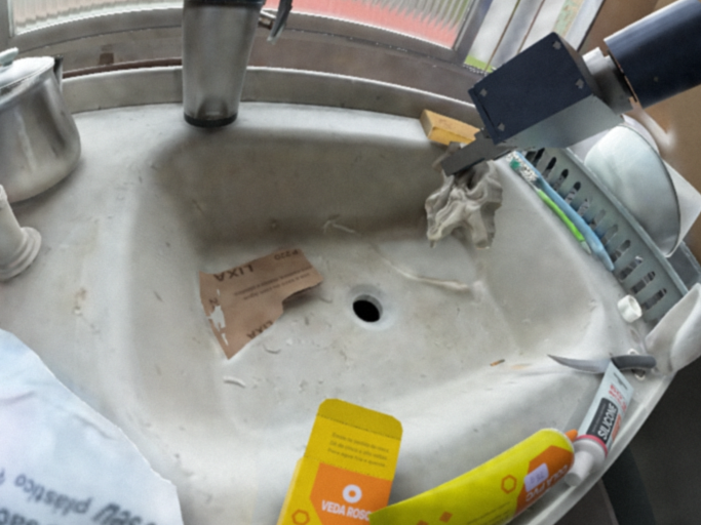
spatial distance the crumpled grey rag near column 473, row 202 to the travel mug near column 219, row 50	27.0 cm
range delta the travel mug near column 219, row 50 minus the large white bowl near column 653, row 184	-5.1 cm
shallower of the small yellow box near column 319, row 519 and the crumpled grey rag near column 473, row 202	the small yellow box
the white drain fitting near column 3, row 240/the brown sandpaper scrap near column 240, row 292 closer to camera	the white drain fitting
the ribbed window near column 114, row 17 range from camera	35.2 cm
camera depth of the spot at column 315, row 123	37.7 cm
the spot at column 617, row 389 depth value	21.6 cm
